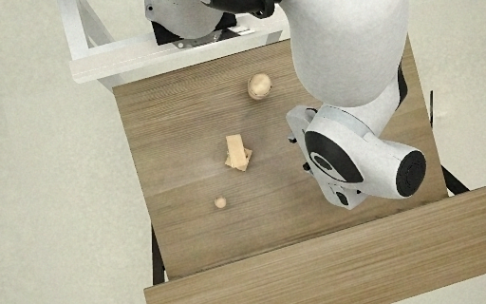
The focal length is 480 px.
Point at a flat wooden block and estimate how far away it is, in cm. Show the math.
Position in the image: (236, 144)
Opposite edges: (232, 135), (239, 166)
Size in pixels = √((239 − 232)² + (166 − 135)²) = 32 px
True size ≈ 6.1 cm
Distance from the camera = focal length × true size ÷ size in pixels = 480 × 6.1 ÷ 32 = 91.5 cm
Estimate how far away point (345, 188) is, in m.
0.811
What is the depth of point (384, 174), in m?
0.676
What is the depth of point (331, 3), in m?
0.376
